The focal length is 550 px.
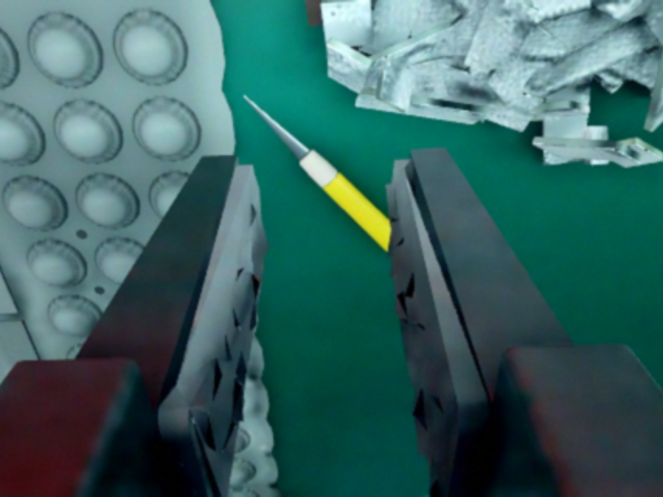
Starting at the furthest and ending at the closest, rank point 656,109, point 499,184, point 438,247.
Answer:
point 499,184 > point 656,109 > point 438,247

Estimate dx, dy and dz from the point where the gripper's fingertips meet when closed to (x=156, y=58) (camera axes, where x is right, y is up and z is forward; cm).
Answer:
(-4.6, 4.6, 7.4)

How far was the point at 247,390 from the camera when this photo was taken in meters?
0.22

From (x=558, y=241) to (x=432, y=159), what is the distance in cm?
14.0

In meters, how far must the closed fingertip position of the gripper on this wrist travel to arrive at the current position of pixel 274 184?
0.11

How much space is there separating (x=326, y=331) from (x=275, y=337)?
0.065 ft

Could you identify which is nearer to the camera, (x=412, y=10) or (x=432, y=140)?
(x=412, y=10)

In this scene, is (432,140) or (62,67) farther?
(432,140)

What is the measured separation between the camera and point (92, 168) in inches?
6.64

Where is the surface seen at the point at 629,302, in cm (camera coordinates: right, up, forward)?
(10.9, -2.0, 20.3)

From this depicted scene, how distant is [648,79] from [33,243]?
19.2cm

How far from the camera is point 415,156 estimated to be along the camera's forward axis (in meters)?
0.07

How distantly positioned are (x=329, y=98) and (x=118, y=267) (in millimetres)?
89

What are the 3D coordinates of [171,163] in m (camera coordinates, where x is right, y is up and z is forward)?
(-0.049, 0.026, 0.168)

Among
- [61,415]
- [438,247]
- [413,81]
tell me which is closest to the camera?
[61,415]

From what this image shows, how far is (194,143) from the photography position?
0.16 meters

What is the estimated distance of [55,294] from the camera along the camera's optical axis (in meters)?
0.20

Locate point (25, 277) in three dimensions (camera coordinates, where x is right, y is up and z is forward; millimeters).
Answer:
(-107, -10, 191)

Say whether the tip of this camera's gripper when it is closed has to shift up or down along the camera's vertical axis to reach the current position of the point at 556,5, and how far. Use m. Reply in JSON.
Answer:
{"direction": "up", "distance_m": 0.048}

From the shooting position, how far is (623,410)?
0.03 m

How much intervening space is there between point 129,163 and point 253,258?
0.12m

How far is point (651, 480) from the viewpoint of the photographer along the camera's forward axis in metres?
0.02

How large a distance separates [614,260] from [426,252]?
0.17 m

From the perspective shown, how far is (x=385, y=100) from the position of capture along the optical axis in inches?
5.52

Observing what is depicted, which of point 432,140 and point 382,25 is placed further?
point 432,140

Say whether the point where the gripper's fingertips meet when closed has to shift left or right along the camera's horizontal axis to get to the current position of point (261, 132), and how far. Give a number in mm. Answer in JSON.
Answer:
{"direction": "left", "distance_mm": 20}

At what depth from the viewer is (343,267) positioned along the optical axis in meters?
0.19
